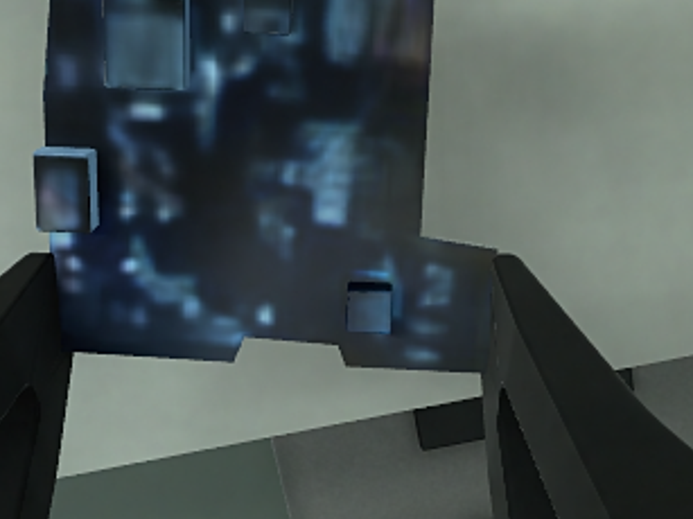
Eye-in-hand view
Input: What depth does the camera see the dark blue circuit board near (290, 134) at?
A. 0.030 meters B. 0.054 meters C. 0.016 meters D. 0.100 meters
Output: D.
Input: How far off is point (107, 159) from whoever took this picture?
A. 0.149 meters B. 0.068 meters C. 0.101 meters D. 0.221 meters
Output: C.
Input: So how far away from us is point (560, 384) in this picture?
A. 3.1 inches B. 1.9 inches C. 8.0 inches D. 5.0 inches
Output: A.
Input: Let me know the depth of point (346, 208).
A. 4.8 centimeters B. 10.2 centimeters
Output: B.
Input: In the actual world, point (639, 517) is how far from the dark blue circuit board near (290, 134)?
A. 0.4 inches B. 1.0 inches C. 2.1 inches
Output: C.
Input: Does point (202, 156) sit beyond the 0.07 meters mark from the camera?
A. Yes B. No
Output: A.
